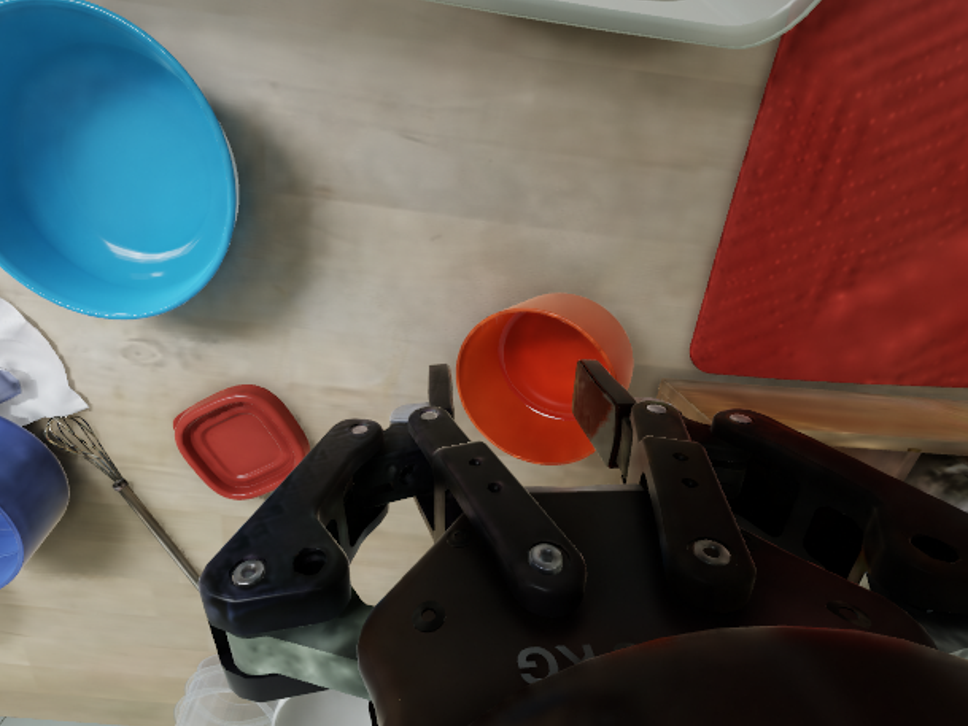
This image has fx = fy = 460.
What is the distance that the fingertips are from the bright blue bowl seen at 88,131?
The bright blue bowl seen at 88,131 is 21.7 cm away.
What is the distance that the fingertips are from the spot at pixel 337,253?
The spot at pixel 337,253 is 11.6 cm away.
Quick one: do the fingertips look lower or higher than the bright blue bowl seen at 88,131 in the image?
In the image, the fingertips appear lower than the bright blue bowl seen at 88,131.
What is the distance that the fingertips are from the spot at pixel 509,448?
The spot at pixel 509,448 is 5.8 cm away.
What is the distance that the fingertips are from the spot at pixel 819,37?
The spot at pixel 819,37 is 19.8 cm away.
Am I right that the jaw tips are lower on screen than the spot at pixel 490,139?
Yes.
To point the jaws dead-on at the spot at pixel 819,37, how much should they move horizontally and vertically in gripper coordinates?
The alignment correction needed for the spot at pixel 819,37 in the gripper frame is 13.3 cm to the right and 12.4 cm up.
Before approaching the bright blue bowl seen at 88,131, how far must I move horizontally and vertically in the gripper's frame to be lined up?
To line the gripper up with the bright blue bowl seen at 88,131 in its own frame, it should move 18.3 cm to the left and 9.0 cm up.
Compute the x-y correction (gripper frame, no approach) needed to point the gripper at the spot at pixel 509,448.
Aligning the claw with the spot at pixel 509,448 in the tool frame takes 0.9 cm to the right and 4.8 cm down.
